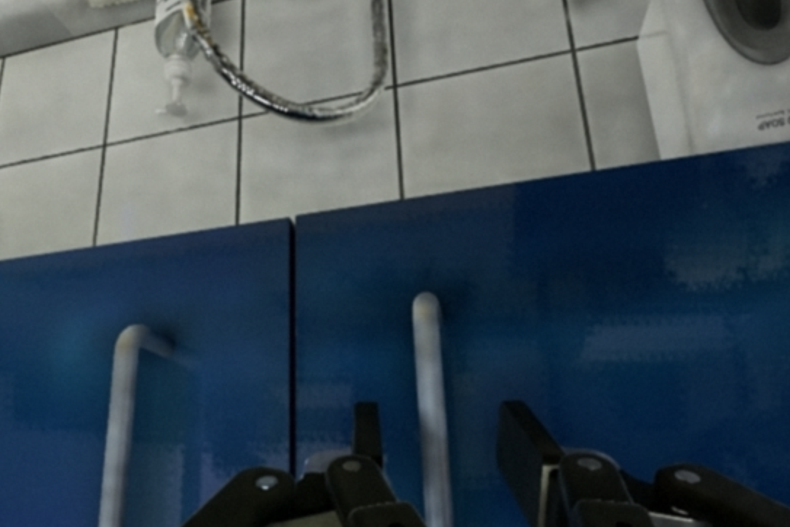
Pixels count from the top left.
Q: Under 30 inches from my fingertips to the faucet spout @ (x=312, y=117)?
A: yep
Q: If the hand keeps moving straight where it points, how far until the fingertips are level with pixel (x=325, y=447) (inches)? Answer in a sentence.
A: The forward offset of pixel (x=325, y=447) from the gripper's fingertips along the approach axis is 1.0 inches.
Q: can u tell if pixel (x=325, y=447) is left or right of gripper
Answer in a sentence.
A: Horizontally, pixel (x=325, y=447) is offset from the gripper to the left.
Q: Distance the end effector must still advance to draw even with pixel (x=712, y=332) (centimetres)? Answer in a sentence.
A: Pixel (x=712, y=332) lies ahead of the gripper tips, along the gripper axis, by 1.5 centimetres.
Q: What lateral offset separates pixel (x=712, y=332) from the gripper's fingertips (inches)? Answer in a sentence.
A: The off-center distance of pixel (x=712, y=332) from the gripper centerline is 3.5 inches to the right.
